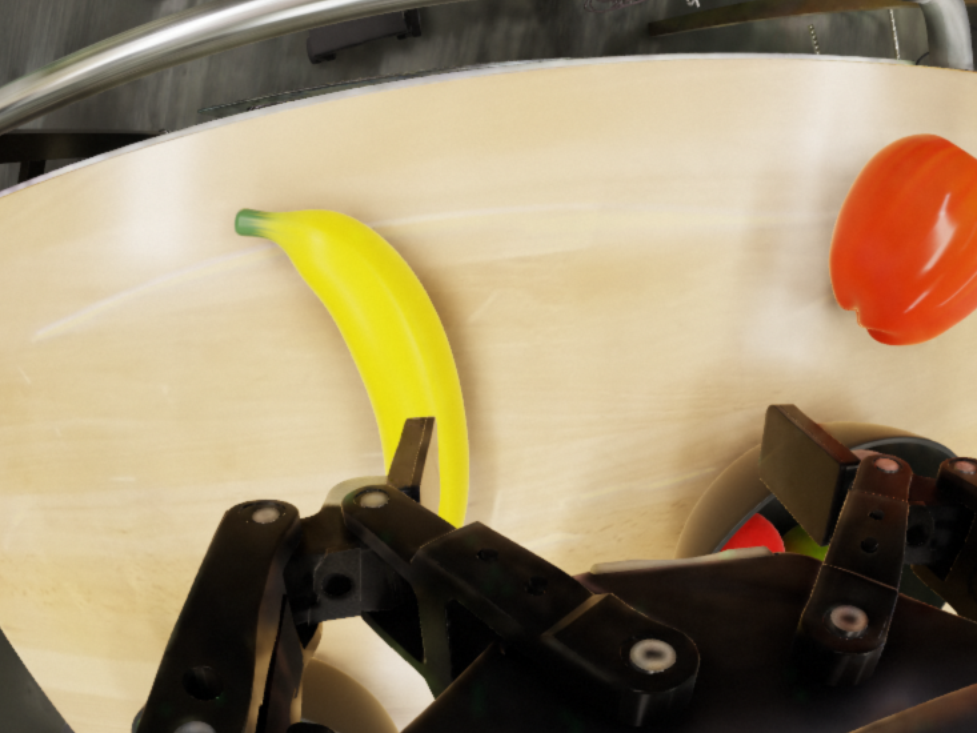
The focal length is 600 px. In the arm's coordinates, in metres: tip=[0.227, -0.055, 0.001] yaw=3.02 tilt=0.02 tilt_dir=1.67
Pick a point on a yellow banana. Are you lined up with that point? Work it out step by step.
Yellow banana: at (345, 257)
Spot straight below the gripper: (552, 333)
Gap right in the picture ≈ -0.078 m
Gap up in the picture ≈ 0.038 m
Picture right, in the arm's axes = (cos(yaw), sin(yaw)) = (cos(3.02), sin(3.02)) = (-0.993, 0.121)
Picture up, in the arm's axes = (-sin(yaw), cos(yaw)) = (-0.121, -0.993)
Move = gap right * picture right + gap up * picture up = -0.078 * (-0.993, 0.121) + 0.038 * (-0.121, -0.993) = (0.073, -0.047) m
Goal = tip + move = (0.227, -0.055) + (0.073, -0.047) = (0.300, -0.102) m
Length of the move = sqrt(0.073^2 + (-0.047)^2) = 0.087 m
Lined up (within 0.02 m)? 0.087 >= 0.02, so no
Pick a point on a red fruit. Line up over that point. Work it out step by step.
Red fruit: at (963, 224)
Spot straight below the gripper: (552, 333)
Gap right in the picture ≈ 0.139 m
Gap up in the picture ≈ 0.061 m
Picture right, in the arm's axes = (cos(yaw), sin(yaw)) = (cos(3.02), sin(3.02)) = (-0.993, 0.121)
Picture up, in the arm's axes = (-sin(yaw), cos(yaw)) = (-0.121, -0.993)
Move = gap right * picture right + gap up * picture up = 0.139 * (-0.993, 0.121) + 0.061 * (-0.121, -0.993) = (-0.145, -0.044) m
Goal = tip + move = (0.227, -0.055) + (-0.145, -0.044) = (0.082, -0.099) m
Length of the move = sqrt((-0.145)^2 + (-0.044)^2) = 0.152 m
Lined up before the move (within 0.02 m)? 0.152 >= 0.02, so no
